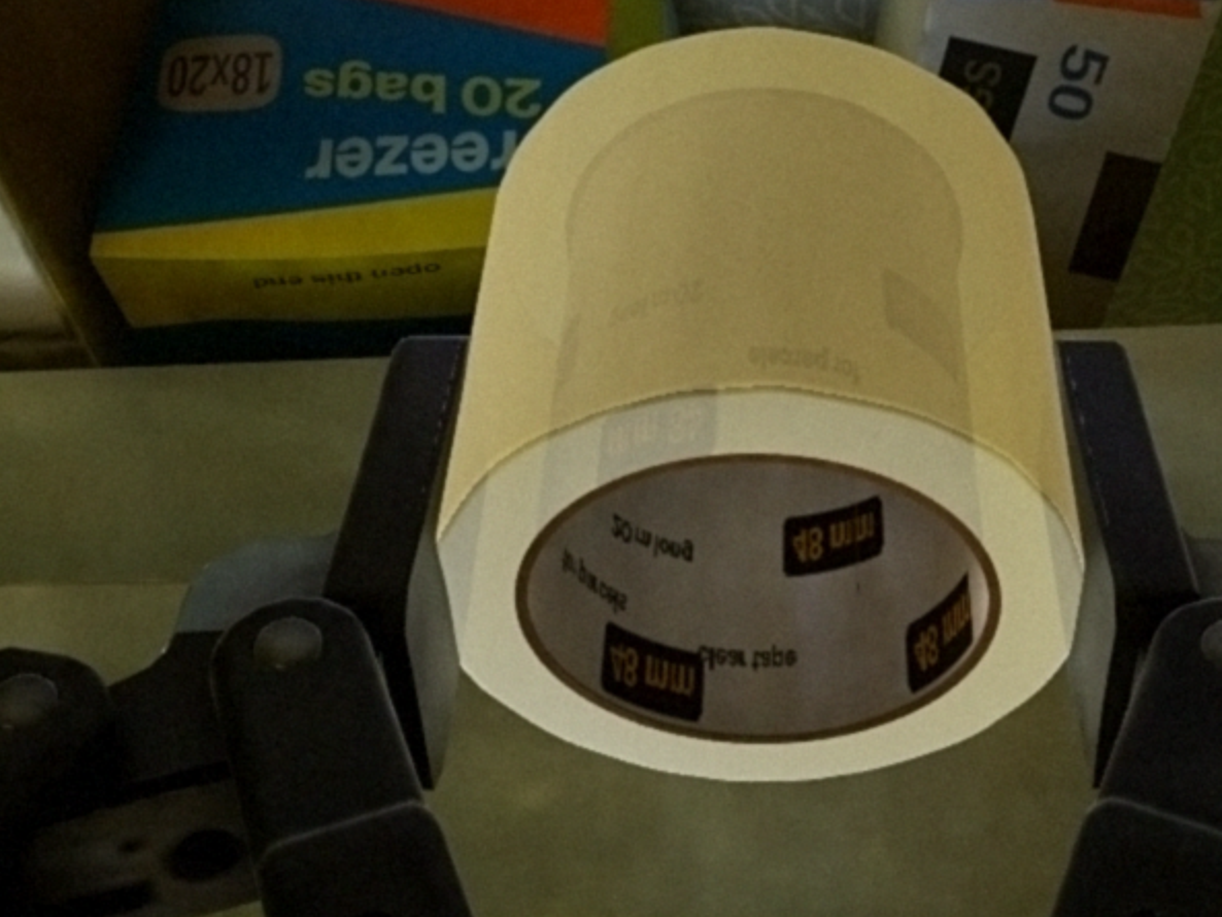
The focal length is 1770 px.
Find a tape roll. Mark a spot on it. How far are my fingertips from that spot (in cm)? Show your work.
Where the fingertips would meet: at (758, 385), depth: about 17.9 cm
Tape roll: at (693, 458), depth: about 14.2 cm
Forward = object depth - fingertip depth = 14.2 - 17.9 = -3.7 cm
Right of the fingertips: about -0.5 cm
Down from the fingertips: about 0.4 cm
Total distance = sqrt(forward^2 + right^2 + down^2) = sqrt((-3.7)^2 + (-0.5)^2 + 0.4^2) = 3.8 cm
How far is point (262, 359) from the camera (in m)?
0.328
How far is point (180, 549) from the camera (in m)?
0.270
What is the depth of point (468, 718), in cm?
21.6
